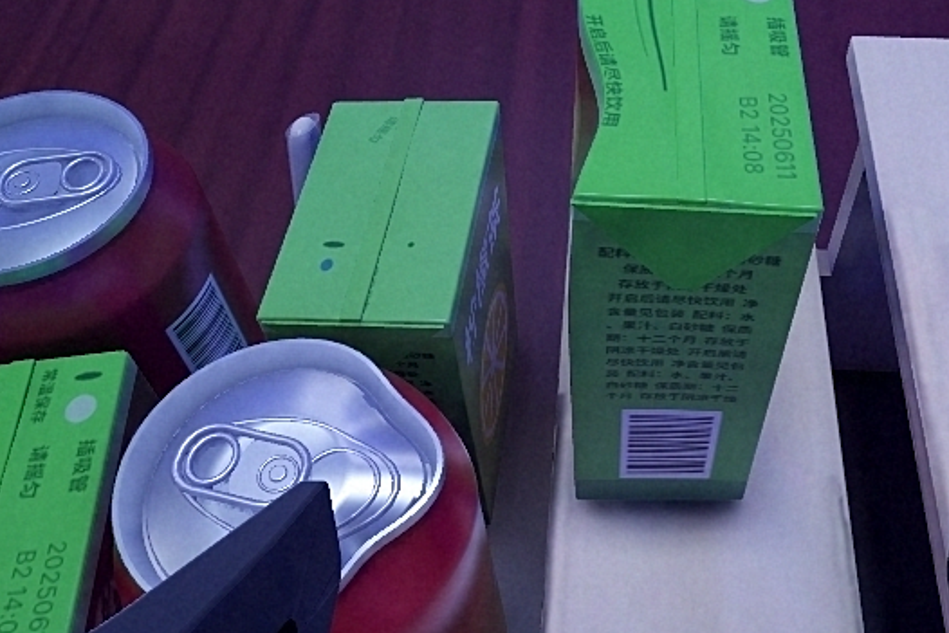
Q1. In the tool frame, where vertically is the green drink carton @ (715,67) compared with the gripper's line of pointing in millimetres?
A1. Up: 27 millimetres.

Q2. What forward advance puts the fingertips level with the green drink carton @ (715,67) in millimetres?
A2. 78 millimetres.

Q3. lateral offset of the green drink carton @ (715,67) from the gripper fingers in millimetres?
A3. Right: 12 millimetres.

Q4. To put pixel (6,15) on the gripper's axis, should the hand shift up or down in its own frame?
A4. Down.

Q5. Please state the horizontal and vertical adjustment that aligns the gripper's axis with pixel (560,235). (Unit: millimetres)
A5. Left: 27 millimetres and down: 85 millimetres.

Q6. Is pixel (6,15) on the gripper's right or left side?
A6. Left.

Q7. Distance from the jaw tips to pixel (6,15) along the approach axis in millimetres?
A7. 332 millimetres.

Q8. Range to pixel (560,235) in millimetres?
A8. 353 millimetres.

